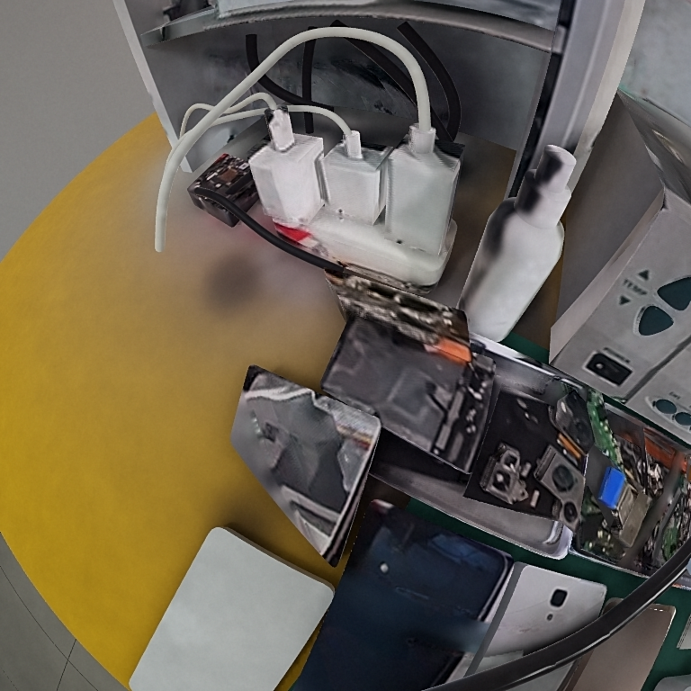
the grey angular block located at (319, 470) depth value:
6.2 inches
the hot air hose located at (555, 659) z distance from camera:
3.6 inches
the white phone located at (231, 621) depth:
5.2 inches
camera depth of the charger located at (355, 197):
8.0 inches
proximity winner the spot at (347, 328) vs the spot at (387, 517):
the spot at (387, 517)
